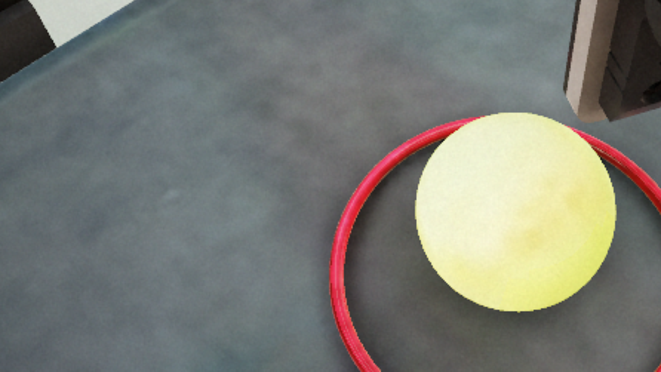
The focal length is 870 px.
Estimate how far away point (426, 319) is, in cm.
30.7
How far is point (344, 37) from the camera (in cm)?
38.9
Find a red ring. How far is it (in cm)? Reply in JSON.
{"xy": [338, 243], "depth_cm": 32.1}
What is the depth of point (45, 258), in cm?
33.5
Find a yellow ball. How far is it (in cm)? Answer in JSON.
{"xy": [526, 240], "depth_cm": 25.8}
